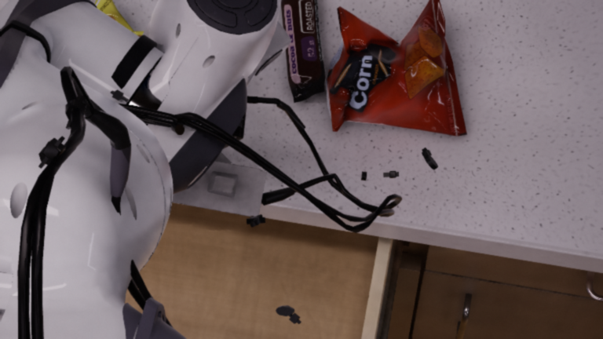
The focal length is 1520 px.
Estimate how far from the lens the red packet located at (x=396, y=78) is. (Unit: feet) Depth: 4.6 feet.
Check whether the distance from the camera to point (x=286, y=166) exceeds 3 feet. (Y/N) Y
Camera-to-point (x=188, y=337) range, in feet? It's 5.0 feet away.
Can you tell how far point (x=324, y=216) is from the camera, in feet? Around 4.7 feet.
